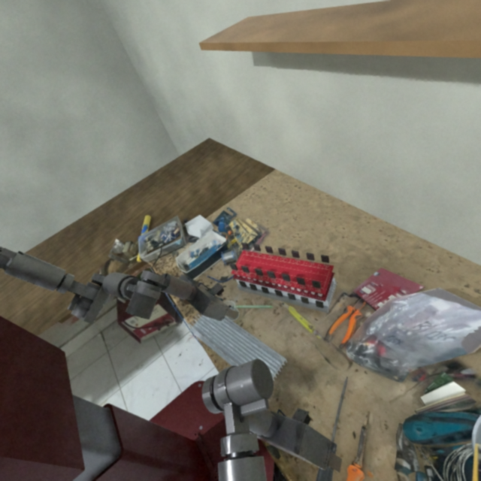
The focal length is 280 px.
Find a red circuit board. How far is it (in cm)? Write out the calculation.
Location: (292, 269)
Edge pixels: (240, 256), (330, 276)
Apparent size = √((330 - 240)² + (276 - 256)²) = 92 px
Actual size ≈ 29.5 cm
Distance = focal length · actual size / apparent size = 280 · 29.5 / 92 = 89.8 cm
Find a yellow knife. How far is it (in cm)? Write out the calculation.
Location: (297, 318)
Edge pixels: (282, 302), (321, 338)
Apparent size = √((321 - 282)² + (338 - 302)²) = 53 px
Actual size ≈ 15.7 cm
Distance = focal length · actual size / apparent size = 280 · 15.7 / 53 = 82.9 cm
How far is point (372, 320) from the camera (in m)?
0.729
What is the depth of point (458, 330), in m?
0.642
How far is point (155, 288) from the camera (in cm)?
62.4
